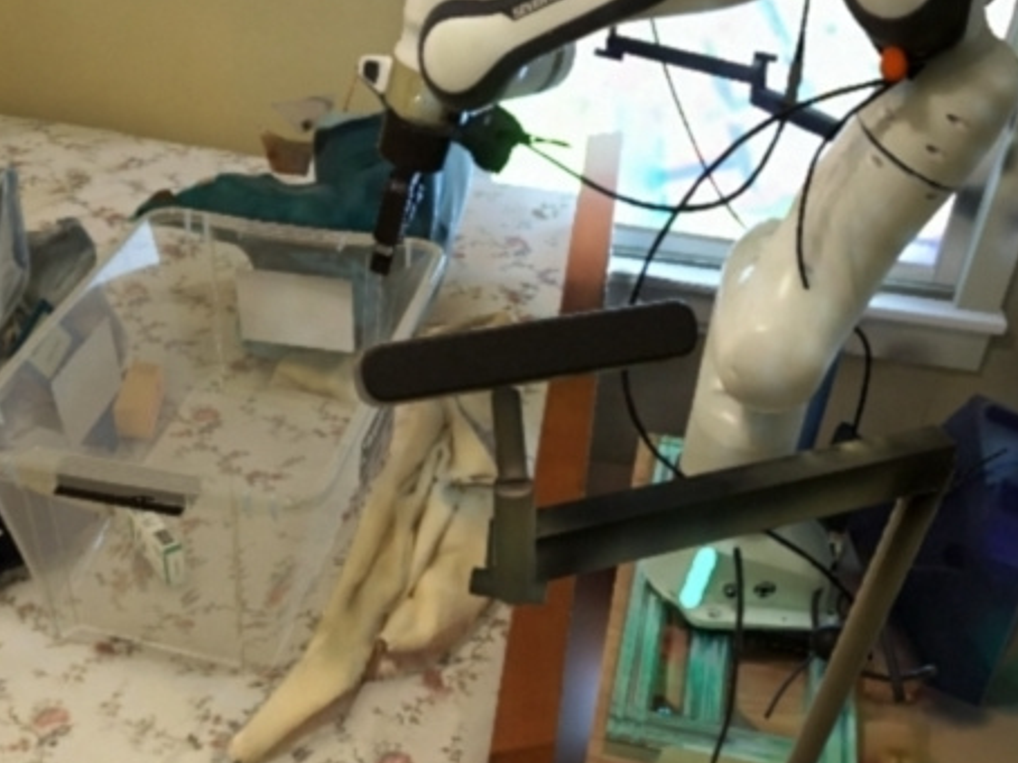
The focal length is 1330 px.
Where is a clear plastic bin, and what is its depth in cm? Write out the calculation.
Pixel: (81, 389)
Opposite edges: (6, 365), (373, 477)
Apparent span = sqrt((373 - 6)^2 + (477 - 365)^2) = 384 px
Real span ≈ 40.3 cm
Depth = focal length * real span / apparent span = 1330 * 40.3 / 384 = 139.6 cm
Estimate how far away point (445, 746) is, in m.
1.369
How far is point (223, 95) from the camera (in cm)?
251.2
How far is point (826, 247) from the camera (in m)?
1.147
